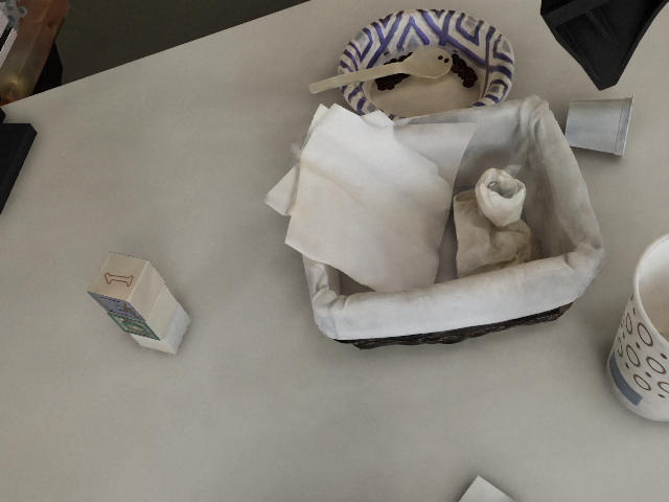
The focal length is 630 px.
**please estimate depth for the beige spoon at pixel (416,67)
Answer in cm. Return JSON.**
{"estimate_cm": 57.9}

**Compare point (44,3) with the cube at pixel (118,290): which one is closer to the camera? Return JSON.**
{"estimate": "cube at pixel (118,290)"}

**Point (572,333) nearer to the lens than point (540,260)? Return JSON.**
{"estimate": false}

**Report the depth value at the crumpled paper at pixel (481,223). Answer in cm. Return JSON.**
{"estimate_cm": 44.8}

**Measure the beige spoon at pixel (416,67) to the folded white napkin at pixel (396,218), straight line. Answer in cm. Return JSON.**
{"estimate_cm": 19.7}

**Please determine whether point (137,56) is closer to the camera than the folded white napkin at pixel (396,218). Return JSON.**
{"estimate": false}

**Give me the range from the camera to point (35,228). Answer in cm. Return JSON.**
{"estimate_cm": 54.2}

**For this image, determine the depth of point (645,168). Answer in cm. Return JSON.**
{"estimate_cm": 50.5}

